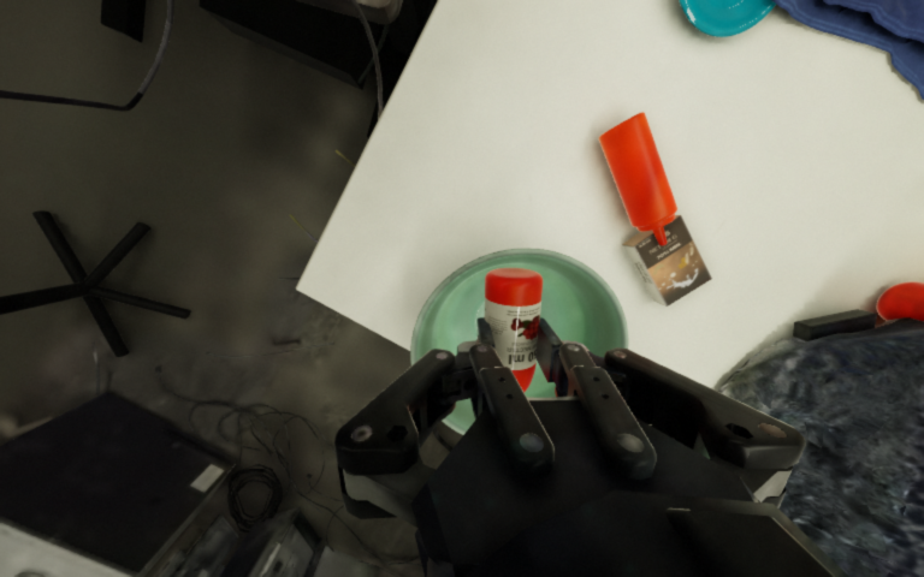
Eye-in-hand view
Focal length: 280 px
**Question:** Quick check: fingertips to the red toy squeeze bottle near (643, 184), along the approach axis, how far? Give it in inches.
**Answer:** Approximately 3.4 inches.

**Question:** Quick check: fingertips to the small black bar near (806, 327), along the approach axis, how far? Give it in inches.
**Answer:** Approximately 4.3 inches.

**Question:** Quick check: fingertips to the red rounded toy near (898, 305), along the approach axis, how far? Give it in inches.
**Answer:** Approximately 4.1 inches.

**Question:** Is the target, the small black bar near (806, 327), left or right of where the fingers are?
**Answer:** Right.

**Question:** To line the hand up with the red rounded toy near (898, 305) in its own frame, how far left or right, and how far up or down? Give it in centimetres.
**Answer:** 41.5 centimetres to the right / 2.2 centimetres down.

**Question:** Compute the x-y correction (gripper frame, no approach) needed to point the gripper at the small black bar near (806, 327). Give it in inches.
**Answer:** 13.2 inches to the right / 1.9 inches down.

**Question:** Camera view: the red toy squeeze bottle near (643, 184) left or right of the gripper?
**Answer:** Right.

